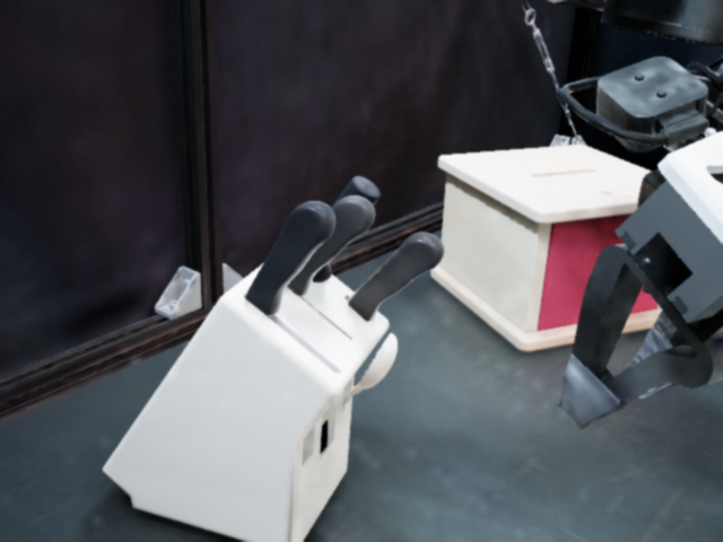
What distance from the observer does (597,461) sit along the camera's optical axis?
0.459 metres

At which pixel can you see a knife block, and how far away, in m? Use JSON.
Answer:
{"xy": [257, 410], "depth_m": 0.346}

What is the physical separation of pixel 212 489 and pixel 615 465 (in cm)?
23.4

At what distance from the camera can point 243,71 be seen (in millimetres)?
573

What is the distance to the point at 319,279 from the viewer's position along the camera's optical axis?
14.71 inches

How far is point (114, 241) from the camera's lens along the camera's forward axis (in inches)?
20.78

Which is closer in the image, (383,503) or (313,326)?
(313,326)

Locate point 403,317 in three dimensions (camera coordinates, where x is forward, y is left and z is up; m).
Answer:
(0.620, -0.034, -0.037)

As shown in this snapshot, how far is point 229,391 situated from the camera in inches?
13.70

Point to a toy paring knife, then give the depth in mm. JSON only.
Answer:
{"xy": [427, 252], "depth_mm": 349}

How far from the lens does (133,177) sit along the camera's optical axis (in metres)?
0.525

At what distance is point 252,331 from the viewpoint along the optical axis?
13.07 inches

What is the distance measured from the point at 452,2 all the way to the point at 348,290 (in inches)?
18.25

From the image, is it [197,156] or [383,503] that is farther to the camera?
[197,156]

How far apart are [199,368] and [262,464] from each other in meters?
0.053

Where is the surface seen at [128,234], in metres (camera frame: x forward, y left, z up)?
(0.535, 0.160, 0.025)

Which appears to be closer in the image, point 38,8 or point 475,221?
point 38,8

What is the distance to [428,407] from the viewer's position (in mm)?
504

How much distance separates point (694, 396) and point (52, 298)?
0.429 metres
